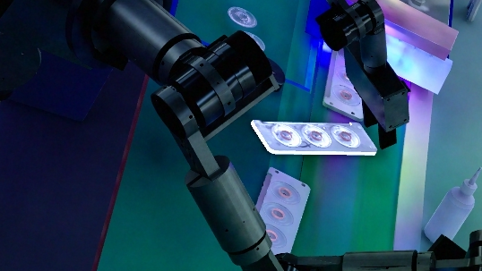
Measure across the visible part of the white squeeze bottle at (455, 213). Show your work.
True size ≈ 4.7 cm
Opposite edges: (440, 204), (464, 219)
Size in the image = √((464 - 440)² + (219 - 204)²) = 28 px
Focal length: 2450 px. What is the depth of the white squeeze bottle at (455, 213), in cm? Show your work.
Depth = focal length · true size / size in the image = 2450 · 4.7 / 28 = 411.2 cm
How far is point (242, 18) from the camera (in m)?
4.21
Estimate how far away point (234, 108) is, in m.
3.16
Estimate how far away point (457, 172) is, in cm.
414.3
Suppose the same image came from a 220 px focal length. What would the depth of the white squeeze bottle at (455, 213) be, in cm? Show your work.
Depth = focal length · true size / size in the image = 220 · 4.7 / 28 = 36.9 cm
